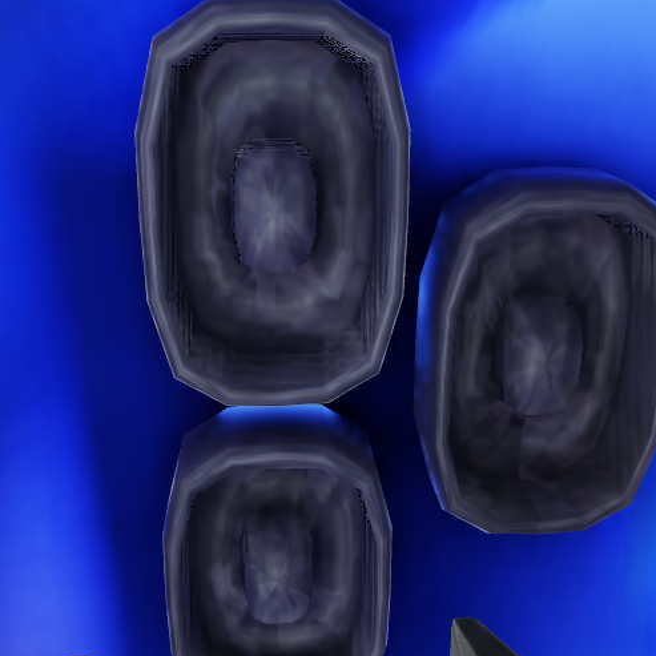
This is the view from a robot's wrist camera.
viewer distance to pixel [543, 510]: 10.9 cm
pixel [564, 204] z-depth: 9.2 cm
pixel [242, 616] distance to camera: 12.1 cm
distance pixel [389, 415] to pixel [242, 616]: 3.9 cm
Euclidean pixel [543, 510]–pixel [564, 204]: 4.4 cm
